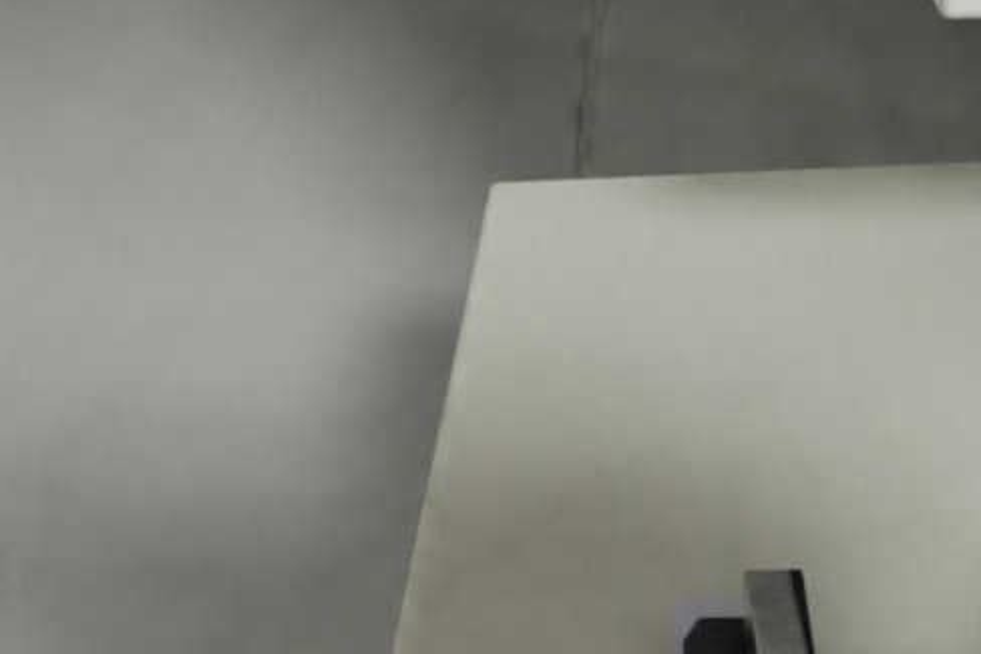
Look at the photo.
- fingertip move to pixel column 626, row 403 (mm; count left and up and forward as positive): +40, +9, +61
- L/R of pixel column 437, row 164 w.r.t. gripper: left
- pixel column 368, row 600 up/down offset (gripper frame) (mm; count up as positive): -75
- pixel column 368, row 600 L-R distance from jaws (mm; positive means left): +104
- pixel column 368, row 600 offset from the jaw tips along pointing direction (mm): 173
